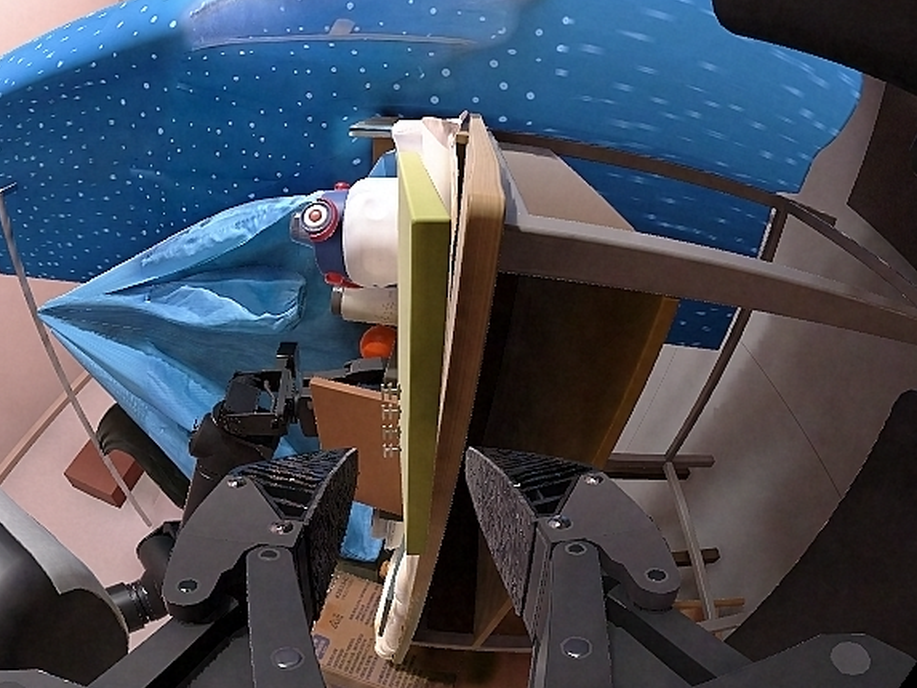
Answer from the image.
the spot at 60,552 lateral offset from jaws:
29.8 cm to the left
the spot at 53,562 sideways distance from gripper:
29.1 cm to the left
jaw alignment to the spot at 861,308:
30.7 cm to the right / 5.8 cm up
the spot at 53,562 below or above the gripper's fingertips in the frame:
below
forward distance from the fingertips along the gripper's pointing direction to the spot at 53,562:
7.8 cm
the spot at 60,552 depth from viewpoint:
24.7 cm
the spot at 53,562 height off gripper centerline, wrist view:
15.4 cm down
